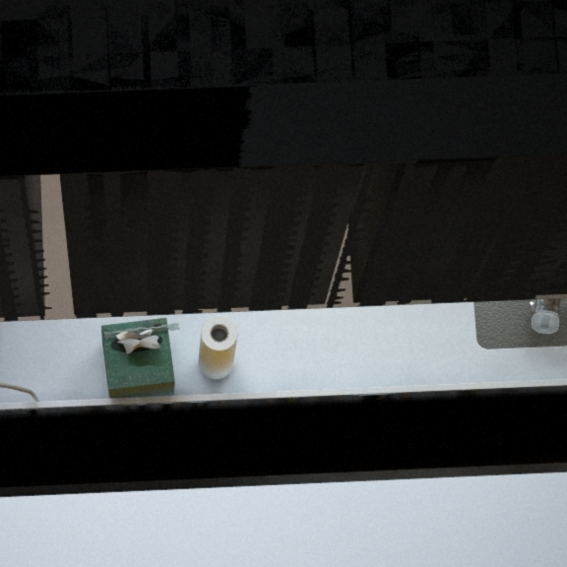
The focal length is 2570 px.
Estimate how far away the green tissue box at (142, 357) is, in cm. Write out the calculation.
Real span ≈ 11.9 cm
Edge pixels: (104, 359), (172, 356)
Span in the image = √((172 − 104)² + (359 − 356)²) = 68 px
Distance from the camera = focal length × real span ÷ span in the image = 2570 × 11.9 ÷ 68 = 449.8 cm
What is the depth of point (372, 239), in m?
3.575
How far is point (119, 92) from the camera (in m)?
3.204
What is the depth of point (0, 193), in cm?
325.0
